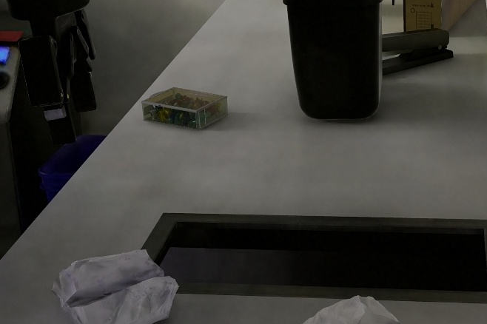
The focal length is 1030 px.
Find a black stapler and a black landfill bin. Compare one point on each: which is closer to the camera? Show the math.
Black stapler: at (420, 46), depth ≈ 153.5 cm
Black landfill bin: at (341, 21), depth ≈ 126.8 cm
Depths: 126.8 < 153.5
Closer to the camera: black landfill bin
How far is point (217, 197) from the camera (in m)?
1.11
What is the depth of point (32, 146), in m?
2.73
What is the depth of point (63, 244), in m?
1.02
